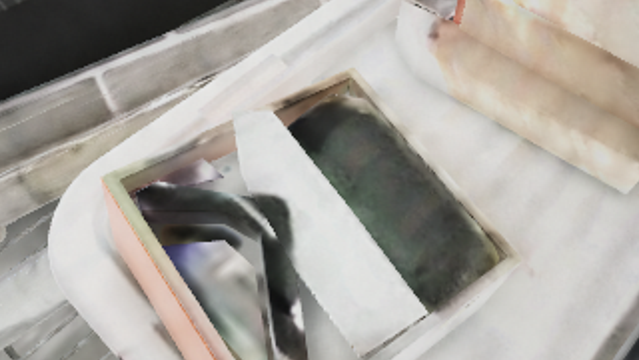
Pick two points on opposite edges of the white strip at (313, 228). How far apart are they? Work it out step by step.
Real size ≈ 12.1 cm
Endpoints: (231, 118), (394, 335)
Size in pixels = √((394 − 231)² + (335 − 118)²) = 271 px
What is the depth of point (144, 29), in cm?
57.6
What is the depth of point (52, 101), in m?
0.496
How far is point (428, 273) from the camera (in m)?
0.284
